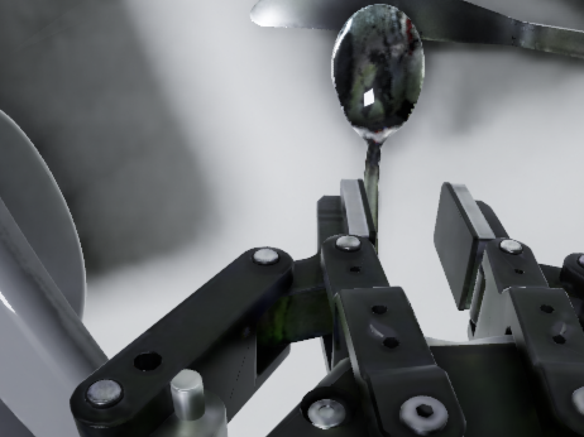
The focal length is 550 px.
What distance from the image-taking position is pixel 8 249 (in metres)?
0.113

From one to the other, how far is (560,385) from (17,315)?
11.2 cm

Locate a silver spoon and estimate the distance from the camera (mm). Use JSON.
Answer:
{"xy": [365, 68], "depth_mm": 176}

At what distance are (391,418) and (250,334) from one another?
43 millimetres

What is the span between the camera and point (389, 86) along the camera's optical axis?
0.178 m

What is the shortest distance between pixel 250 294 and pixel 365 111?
99 mm

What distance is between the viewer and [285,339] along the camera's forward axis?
0.121 meters

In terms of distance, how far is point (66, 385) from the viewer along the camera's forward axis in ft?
0.417

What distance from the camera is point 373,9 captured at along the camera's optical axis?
172mm

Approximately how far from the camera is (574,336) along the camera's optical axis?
0.085 meters

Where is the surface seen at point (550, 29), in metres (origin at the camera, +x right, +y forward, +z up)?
(0.091, 0.174, 0.067)

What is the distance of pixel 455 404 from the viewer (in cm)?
7.0

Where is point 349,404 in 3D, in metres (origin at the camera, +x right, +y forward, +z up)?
(0.009, 0.082, -0.029)

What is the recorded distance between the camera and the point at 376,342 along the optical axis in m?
0.085
